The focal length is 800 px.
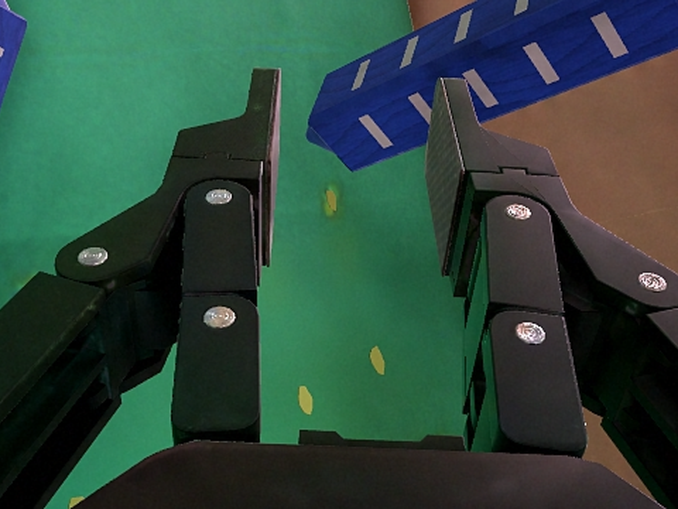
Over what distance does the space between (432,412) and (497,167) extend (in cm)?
29.1

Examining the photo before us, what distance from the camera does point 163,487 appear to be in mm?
76

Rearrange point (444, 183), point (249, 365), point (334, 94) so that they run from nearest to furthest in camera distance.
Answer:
point (249, 365)
point (444, 183)
point (334, 94)

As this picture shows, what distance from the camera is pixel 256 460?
0.08 m

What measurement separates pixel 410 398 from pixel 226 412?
0.32 metres

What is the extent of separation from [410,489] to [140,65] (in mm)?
264

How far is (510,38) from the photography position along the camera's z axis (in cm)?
16.9

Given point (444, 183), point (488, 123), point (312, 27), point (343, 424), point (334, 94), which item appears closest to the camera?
point (444, 183)

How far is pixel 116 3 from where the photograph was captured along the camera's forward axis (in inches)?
12.04

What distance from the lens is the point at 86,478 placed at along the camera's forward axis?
0.26 metres

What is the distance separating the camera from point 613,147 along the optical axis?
1.287ft

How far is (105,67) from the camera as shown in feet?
0.97

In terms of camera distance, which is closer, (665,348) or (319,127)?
(665,348)

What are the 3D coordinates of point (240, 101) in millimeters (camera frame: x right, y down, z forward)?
(-42, -66, 345)

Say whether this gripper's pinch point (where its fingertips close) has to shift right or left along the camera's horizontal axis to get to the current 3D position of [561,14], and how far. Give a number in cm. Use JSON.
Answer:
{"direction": "right", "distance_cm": 4.1}

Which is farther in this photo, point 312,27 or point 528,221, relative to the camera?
point 312,27

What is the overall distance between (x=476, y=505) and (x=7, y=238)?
22.0 cm

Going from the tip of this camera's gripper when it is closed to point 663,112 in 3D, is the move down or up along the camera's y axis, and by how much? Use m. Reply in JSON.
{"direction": "up", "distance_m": 0.037}

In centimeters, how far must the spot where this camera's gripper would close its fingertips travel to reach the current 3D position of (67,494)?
16.8

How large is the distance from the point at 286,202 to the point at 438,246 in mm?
212

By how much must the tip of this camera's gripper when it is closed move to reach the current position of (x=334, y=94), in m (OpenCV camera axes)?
(-0.005, -0.012, 0.037)

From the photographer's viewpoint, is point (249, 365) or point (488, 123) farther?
point (488, 123)

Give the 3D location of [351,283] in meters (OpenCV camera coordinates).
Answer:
(0.006, 0.014, 0.377)

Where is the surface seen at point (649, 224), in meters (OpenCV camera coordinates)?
(0.147, -0.014, 0.384)

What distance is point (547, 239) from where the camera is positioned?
0.12m

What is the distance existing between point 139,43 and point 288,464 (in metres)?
0.26

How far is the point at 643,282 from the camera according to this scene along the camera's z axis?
0.11m
